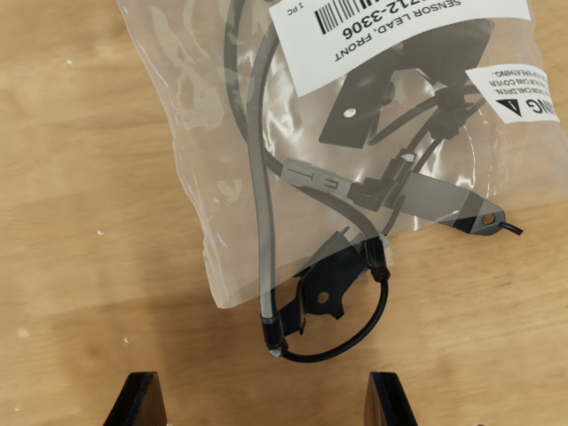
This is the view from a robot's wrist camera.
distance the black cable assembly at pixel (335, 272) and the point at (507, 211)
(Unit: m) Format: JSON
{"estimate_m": 0.129}
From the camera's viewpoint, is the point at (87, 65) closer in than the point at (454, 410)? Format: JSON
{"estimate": true}
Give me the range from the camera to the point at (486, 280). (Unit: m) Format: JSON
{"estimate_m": 0.220}
